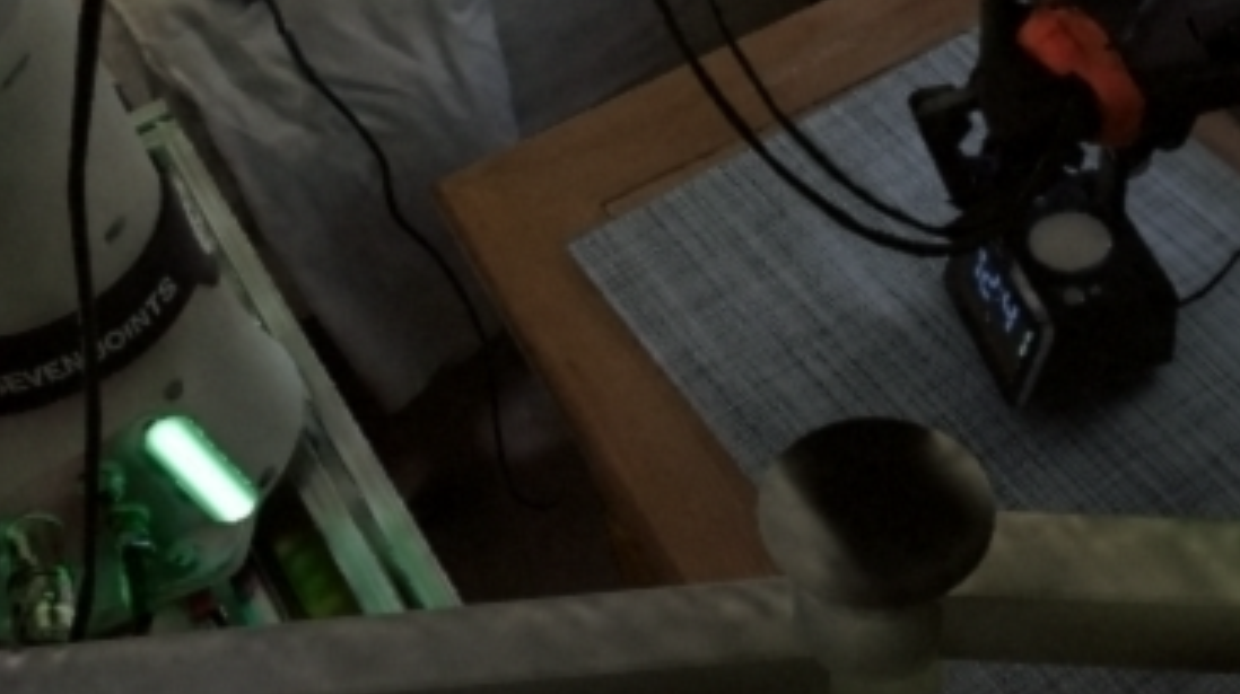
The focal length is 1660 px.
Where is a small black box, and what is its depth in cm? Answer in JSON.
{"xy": [1068, 279], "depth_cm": 82.6}
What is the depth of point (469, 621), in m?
0.328
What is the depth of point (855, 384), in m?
0.895
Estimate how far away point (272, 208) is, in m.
1.252
